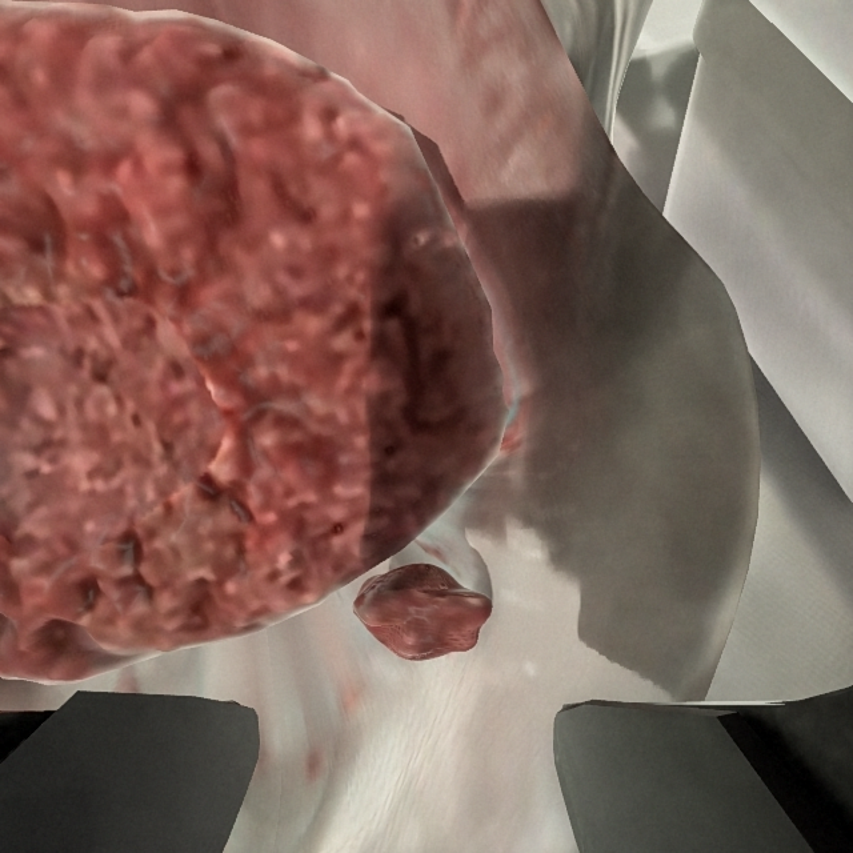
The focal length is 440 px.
distance from fingertips to the surface at column 731, row 193?
Answer:
224 mm
How far is the surface at column 573, row 477 in front of your fingers, counting only the gripper's forward direction?
Answer:
56 mm
you're the gripper. is the surface at column 513, row 60 less than 300 mm from your fingertips? (Y/N)
Answer:
Y
Q: Based on the wrist camera image, which vertical direction must the end effector shift to point directly at the surface at column 573, row 477?
Answer:
up
Is the surface at column 573, row 477 on the left or right of the gripper as seen in the photo?
Answer:
right
